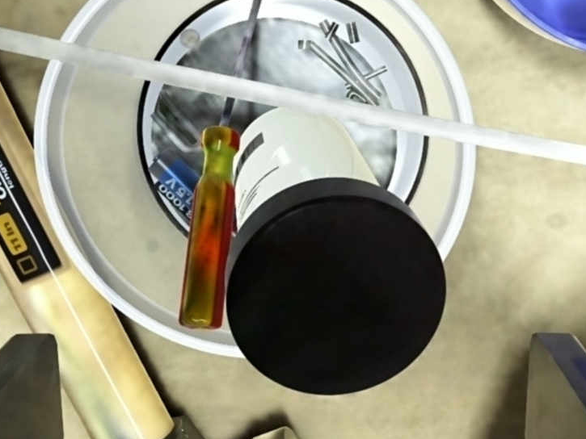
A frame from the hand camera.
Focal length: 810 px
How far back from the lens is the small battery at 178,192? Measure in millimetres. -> 271mm
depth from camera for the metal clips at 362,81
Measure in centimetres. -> 26.5cm
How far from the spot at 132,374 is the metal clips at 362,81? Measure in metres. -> 0.128m
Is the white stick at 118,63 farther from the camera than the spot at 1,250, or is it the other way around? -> The spot at 1,250
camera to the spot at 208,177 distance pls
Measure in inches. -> 9.3in
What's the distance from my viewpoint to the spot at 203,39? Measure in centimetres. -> 26.9cm
